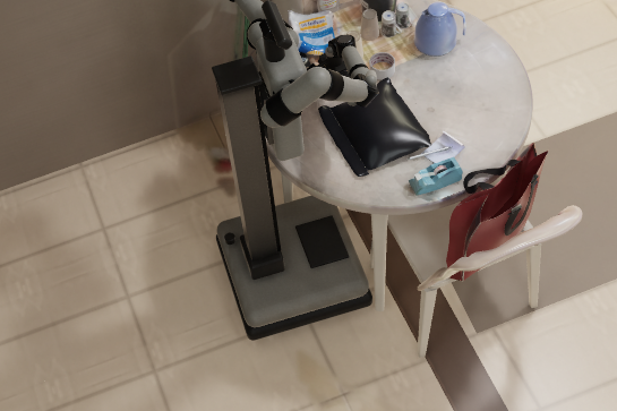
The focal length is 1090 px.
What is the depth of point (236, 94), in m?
3.262
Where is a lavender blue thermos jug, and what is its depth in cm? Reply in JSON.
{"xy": [433, 39], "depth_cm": 376.0}
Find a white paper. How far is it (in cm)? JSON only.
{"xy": [448, 154], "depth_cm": 356.8}
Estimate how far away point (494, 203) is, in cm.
360.3
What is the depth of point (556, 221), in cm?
331.8
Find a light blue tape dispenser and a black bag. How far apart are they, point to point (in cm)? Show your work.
Light blue tape dispenser: pixel (443, 179), depth ≈ 347.4 cm
Black bag: pixel (366, 136), depth ≈ 358.7 cm
Difference in the image plane ≈ 27.0 cm
Depth difference = 358.7 − 347.4 = 11.3 cm
Straight-line distance = √(difference in the image plane² + depth difference²) = √(27.0² + 11.3²) = 29.3 cm
